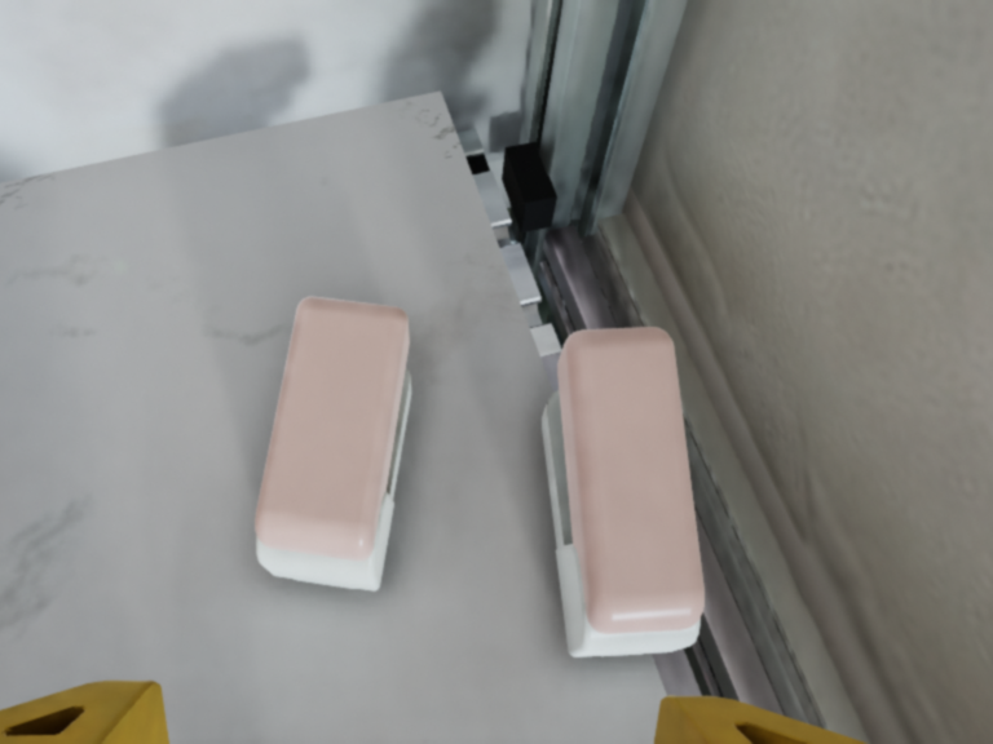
Tell me the distance from the viewpoint to the pink stapler at [362, 428]. (in inches)
7.1 inches.
Distance from the end of the fingers to the surface at [382, 676], please. (in inches)
4.2 inches.
left/right distance from the fingertips to the pink stapler at [362, 428]
(in inches)
Left by 0.5 inches.
